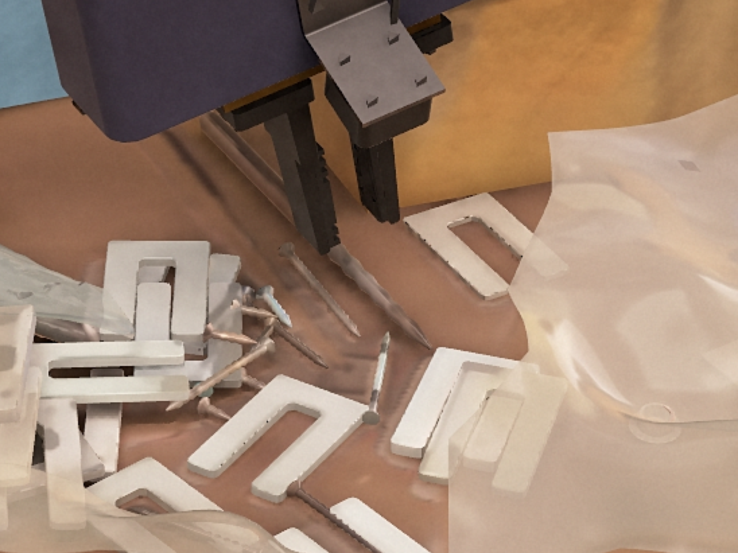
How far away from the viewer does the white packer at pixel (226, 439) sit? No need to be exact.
Looks like 102 centimetres.
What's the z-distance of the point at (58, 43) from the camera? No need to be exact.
I'd say 100 centimetres.
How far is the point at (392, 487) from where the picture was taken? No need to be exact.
Its depth is about 101 centimetres.
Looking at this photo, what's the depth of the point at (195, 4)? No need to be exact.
Looks like 98 centimetres.
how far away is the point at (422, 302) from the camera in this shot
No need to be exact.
Depth: 108 centimetres.
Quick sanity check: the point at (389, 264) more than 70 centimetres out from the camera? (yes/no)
Yes
